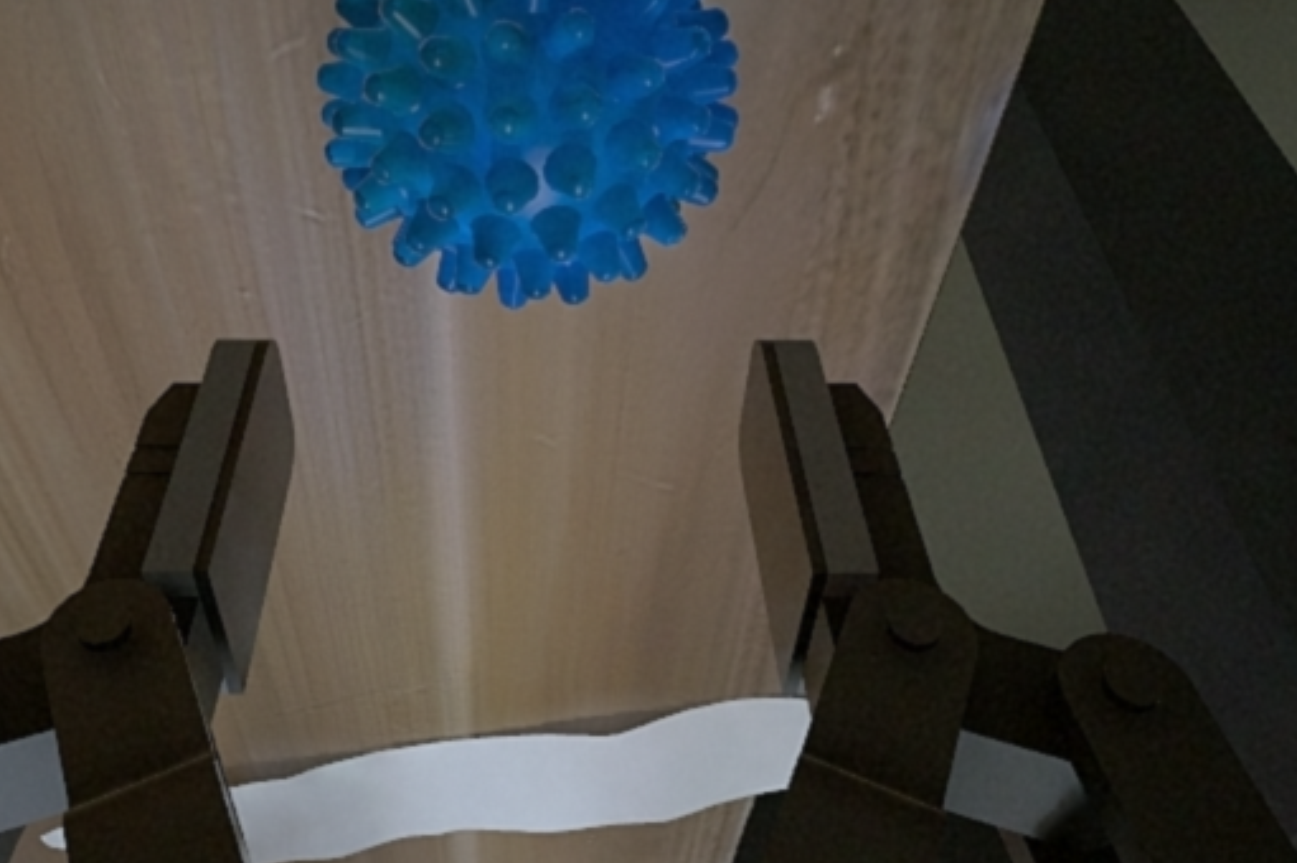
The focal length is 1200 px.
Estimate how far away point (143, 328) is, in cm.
27.9
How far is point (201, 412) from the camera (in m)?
0.135
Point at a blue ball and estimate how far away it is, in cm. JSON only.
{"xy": [526, 158], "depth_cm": 17.1}
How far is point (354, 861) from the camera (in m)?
0.514
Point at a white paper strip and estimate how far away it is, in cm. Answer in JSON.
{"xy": [493, 788], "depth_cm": 45.4}
